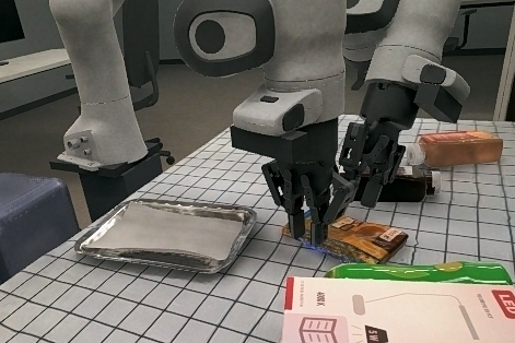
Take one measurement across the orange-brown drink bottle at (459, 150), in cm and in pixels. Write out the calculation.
Actual size ≈ 6.3 cm
Opposite edges: (458, 132), (460, 164)
Apparent size = √((460 - 458)² + (164 - 132)²) = 32 px
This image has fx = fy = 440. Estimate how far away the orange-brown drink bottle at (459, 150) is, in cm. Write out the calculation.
Distance from the camera = focal length × actual size / apparent size = 440 × 6.3 / 32 = 86.6 cm
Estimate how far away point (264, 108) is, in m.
0.450
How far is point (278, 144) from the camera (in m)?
0.450
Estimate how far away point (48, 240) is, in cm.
88.8
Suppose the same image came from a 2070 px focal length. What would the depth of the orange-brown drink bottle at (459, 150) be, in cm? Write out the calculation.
Distance from the camera = focal length × actual size / apparent size = 2070 × 6.3 / 32 = 407.5 cm
